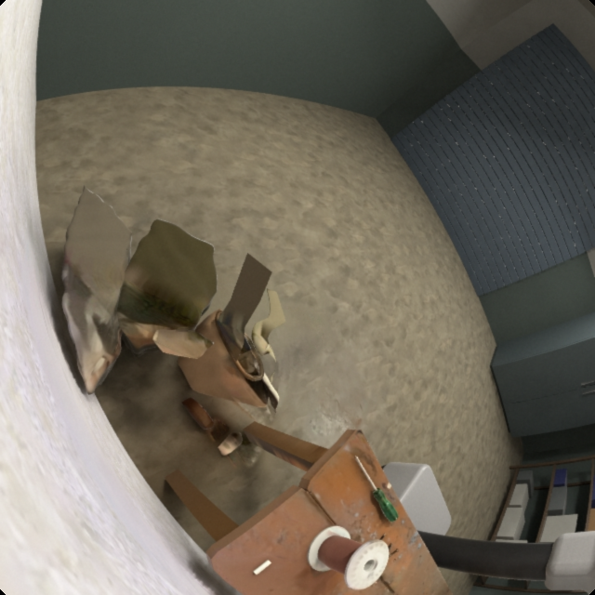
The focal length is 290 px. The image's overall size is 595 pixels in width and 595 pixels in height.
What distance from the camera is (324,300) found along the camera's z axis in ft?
4.119

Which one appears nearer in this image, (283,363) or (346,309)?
(283,363)

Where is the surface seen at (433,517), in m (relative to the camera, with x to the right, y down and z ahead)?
(0.580, 0.936, 0.872)

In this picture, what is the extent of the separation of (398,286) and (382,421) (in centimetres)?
78.9

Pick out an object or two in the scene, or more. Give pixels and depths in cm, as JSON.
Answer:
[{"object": "green handled screwdriver", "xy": [386, 509], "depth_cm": 44.2}]

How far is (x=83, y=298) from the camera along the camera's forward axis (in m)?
0.420

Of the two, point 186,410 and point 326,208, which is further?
point 326,208

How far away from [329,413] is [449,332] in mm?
1257

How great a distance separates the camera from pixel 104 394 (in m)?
0.663

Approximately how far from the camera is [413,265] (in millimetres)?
1825

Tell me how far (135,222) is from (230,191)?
1.440 ft

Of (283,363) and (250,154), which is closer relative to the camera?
(283,363)

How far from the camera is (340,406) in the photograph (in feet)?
3.668

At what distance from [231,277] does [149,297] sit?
1.669ft

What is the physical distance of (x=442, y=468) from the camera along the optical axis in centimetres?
138.6

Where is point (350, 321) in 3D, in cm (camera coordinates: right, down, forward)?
(24.2, 10.9, 130.4)

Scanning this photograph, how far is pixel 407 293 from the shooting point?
5.476 ft

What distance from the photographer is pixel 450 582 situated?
112.3 cm
